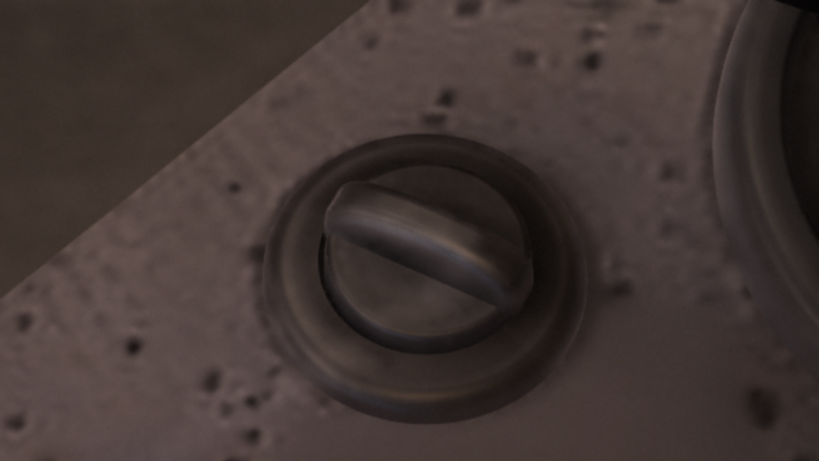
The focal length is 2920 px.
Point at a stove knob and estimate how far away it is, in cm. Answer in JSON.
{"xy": [413, 236], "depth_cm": 47.6}
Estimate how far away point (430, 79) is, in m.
0.514
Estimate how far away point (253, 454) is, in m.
0.478
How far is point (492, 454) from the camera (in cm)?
47.8
